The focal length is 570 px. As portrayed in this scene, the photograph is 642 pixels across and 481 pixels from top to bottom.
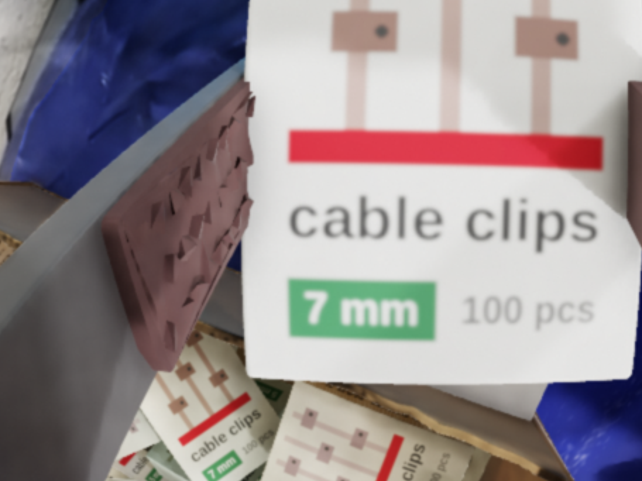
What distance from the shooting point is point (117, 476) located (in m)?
0.37

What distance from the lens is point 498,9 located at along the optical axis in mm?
76

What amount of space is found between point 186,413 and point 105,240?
10.44 inches

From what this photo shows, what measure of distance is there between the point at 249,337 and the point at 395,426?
19.1 cm

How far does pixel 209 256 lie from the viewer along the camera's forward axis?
0.235 feet

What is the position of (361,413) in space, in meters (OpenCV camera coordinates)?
(0.018, 0.083, 0.262)

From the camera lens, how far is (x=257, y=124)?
0.275ft

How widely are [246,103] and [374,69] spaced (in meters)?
0.02

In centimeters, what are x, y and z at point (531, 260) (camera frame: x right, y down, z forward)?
(3.1, 0.3, 8.0)

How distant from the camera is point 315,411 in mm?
267

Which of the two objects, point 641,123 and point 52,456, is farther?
point 641,123

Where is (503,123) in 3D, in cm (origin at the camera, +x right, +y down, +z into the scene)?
(2.6, -1.7, 7.8)

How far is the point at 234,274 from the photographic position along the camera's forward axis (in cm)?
39.4

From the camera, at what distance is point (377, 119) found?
0.08 m

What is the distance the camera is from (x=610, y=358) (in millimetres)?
79

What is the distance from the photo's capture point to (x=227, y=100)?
0.08 metres

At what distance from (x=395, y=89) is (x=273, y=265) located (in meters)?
0.03
